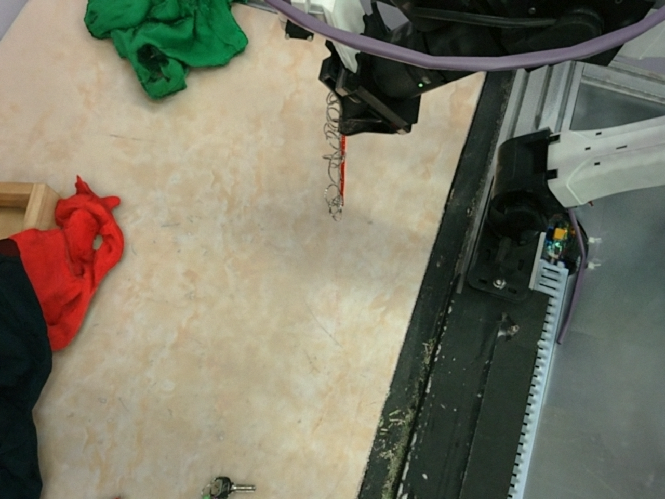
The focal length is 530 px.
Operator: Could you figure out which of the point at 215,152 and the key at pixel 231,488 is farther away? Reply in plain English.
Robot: Between the point at 215,152 and the key at pixel 231,488, the greater distance from the camera belongs to the point at 215,152.
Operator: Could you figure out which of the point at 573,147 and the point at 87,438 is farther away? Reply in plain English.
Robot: Between the point at 573,147 and the point at 87,438, the greater distance from the camera belongs to the point at 87,438.
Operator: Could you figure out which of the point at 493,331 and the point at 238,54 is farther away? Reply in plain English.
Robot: Between the point at 493,331 and the point at 238,54, the greater distance from the camera belongs to the point at 238,54.
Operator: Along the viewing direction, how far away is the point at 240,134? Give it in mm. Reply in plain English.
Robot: The distance between the lens and the point at 240,134 is 742 mm.
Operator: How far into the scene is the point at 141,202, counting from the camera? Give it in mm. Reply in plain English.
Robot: The distance between the camera and the point at 141,202 comes out to 708 mm.
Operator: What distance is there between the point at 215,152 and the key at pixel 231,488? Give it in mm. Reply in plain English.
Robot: The direct distance between the point at 215,152 and the key at pixel 231,488 works out to 429 mm.
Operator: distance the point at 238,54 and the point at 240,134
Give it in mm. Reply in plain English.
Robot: distance from the point at 238,54 to the point at 240,134 is roughly 136 mm
